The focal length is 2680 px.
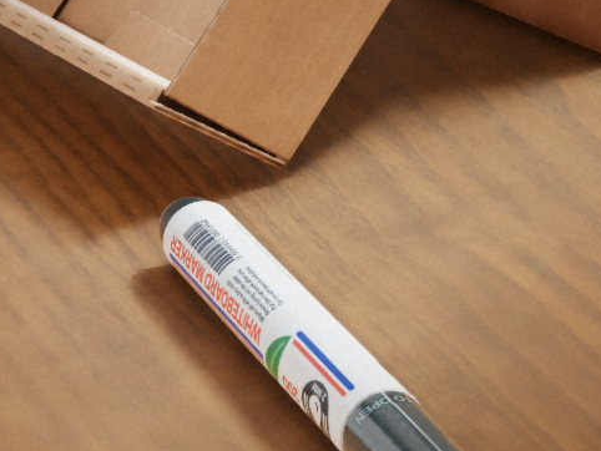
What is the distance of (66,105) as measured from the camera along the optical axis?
25.39 inches

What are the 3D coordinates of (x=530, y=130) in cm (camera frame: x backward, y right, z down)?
(-60.5, 5.2, -2.2)

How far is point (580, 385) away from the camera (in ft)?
1.62

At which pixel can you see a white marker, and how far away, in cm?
(291, 325), 49.2 cm

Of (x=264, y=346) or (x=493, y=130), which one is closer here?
(x=264, y=346)

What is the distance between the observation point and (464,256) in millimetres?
548

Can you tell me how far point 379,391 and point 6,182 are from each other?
166mm

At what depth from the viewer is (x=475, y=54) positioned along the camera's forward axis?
652mm

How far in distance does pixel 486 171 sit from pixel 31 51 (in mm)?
148

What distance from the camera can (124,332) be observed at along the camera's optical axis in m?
0.53

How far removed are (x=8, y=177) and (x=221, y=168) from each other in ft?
0.16

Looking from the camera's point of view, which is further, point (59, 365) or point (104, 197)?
point (104, 197)

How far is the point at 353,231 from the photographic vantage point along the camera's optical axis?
0.56m

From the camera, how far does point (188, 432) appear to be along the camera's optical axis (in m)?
0.49

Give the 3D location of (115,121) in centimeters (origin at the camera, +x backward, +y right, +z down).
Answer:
(-63.3, -4.4, -2.5)

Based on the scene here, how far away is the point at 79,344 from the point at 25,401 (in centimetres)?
2.4

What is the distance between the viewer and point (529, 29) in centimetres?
66.4

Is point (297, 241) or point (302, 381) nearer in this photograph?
point (302, 381)
